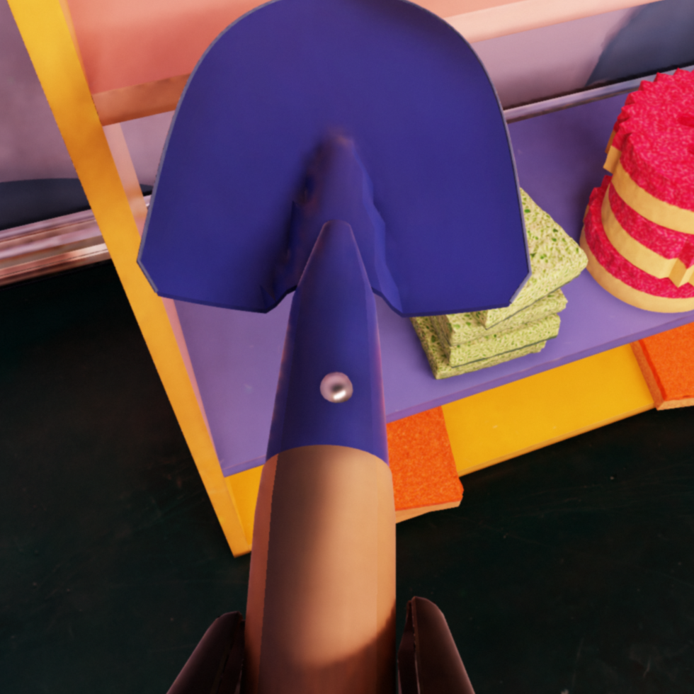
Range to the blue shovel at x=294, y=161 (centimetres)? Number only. 15.2
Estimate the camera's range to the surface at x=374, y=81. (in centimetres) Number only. 16.5
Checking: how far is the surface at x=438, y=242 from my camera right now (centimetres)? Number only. 14.0
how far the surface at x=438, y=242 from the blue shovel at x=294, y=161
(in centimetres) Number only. 3.4
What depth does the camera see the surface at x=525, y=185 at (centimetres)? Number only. 55.9
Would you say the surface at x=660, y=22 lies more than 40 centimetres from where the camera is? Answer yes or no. yes
